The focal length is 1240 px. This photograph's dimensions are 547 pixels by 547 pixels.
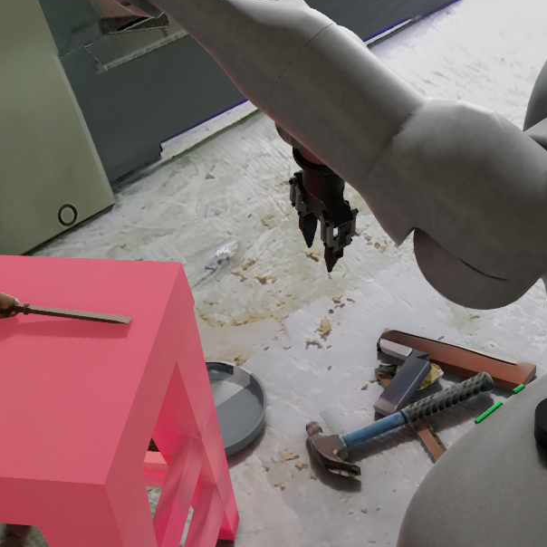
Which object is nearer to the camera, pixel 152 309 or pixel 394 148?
pixel 394 148

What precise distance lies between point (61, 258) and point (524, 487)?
1.851 feet

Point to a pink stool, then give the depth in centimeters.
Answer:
(5,446), 118.5 centimeters

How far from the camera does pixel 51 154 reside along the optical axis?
2.11 meters

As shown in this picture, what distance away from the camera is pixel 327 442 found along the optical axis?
1723mm

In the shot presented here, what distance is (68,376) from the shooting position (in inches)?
49.10

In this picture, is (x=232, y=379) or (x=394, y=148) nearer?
(x=394, y=148)

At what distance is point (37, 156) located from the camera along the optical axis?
2.10 meters

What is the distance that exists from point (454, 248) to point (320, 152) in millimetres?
127

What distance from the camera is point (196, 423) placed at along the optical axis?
56.74 inches

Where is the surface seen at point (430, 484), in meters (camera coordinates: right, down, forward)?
(0.173, 0.233, 1.380)

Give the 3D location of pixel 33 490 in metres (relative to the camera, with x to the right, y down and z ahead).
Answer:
(-0.222, 0.201, 1.162)

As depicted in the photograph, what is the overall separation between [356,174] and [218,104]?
1475 millimetres

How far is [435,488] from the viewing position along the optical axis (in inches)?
53.88

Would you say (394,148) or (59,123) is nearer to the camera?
(394,148)

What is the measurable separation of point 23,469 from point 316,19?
0.52 m

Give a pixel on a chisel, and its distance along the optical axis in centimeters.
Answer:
(4, 304), 130.2 centimeters

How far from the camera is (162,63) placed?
2305mm

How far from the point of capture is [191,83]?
7.655 ft
